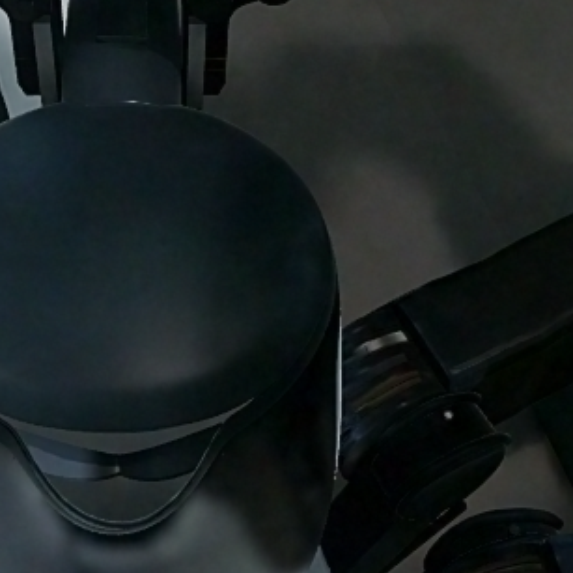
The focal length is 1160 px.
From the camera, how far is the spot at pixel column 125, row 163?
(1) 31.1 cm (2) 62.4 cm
1
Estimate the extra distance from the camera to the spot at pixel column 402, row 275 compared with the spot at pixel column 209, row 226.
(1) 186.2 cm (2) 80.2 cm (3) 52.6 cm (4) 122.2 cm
4
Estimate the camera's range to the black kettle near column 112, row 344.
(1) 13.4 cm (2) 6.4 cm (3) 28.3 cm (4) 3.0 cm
3
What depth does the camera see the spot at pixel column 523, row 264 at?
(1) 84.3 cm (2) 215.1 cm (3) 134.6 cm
1
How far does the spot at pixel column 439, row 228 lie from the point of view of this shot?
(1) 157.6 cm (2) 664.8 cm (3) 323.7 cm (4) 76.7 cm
1
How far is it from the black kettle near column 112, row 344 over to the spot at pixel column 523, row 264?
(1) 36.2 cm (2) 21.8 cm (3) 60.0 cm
3
